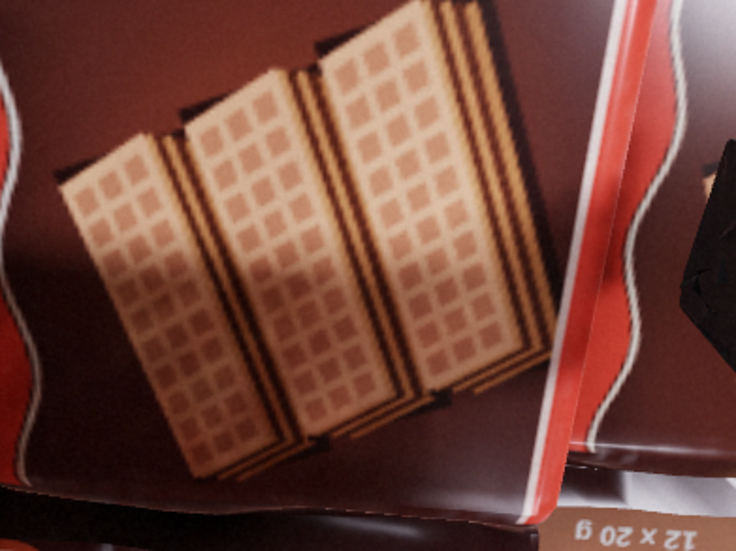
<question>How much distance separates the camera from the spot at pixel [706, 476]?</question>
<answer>It's roughly 13.5 cm from the lens.</answer>
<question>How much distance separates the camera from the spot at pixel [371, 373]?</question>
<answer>It's roughly 10.0 cm from the lens.</answer>
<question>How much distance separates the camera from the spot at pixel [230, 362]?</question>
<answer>It's roughly 10.0 cm from the lens.</answer>
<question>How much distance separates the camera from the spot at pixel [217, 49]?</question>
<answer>It's roughly 8.6 cm from the lens.</answer>
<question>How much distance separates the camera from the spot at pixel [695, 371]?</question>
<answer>It's roughly 12.1 cm from the lens.</answer>
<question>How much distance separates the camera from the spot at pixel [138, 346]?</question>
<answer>It's roughly 9.9 cm from the lens.</answer>
